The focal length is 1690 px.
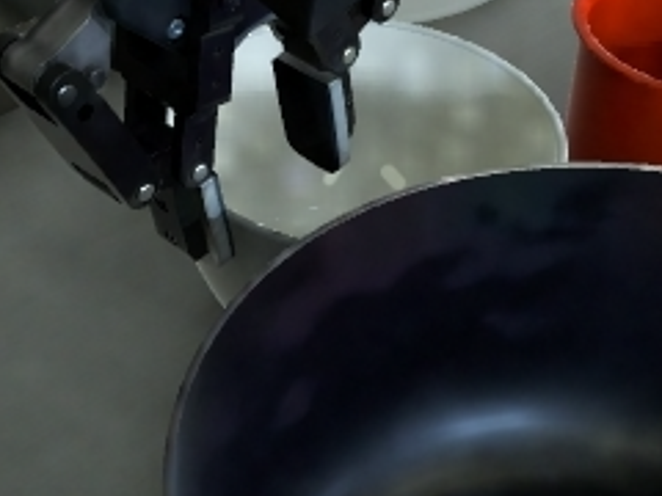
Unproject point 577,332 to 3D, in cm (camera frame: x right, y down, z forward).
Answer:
(7.6, 2.6, 51.9)

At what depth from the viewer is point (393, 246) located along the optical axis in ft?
1.552

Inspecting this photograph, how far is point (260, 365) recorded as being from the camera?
0.452 meters

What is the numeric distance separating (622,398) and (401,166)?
0.126 m

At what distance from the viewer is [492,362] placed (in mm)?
521

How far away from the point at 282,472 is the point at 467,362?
6.9 centimetres

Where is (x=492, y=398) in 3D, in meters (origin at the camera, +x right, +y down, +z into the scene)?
(0.050, 0.047, 0.526)

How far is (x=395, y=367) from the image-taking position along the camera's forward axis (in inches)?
19.92

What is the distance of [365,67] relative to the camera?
0.596m

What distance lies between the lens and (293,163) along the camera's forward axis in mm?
604

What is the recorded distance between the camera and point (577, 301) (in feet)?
1.678

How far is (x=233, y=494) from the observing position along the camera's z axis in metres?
0.467

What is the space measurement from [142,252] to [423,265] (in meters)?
0.148

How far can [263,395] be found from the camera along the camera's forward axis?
0.461m

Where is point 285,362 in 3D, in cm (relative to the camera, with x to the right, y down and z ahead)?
(-1.2, 3.1, 46.4)
